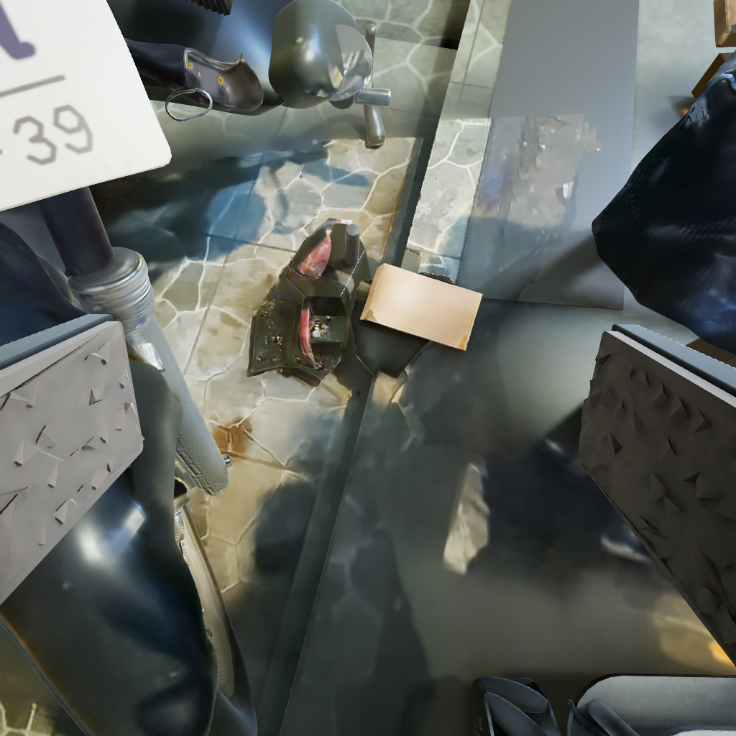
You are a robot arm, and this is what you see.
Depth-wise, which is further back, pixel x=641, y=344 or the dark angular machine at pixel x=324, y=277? The dark angular machine at pixel x=324, y=277.
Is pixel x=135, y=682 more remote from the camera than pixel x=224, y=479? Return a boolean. False
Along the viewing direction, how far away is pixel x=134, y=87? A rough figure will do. 0.20 metres.
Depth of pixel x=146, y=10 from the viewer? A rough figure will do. 0.54 metres.
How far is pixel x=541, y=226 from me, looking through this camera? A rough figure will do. 0.87 metres.
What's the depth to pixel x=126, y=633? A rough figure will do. 0.29 metres.
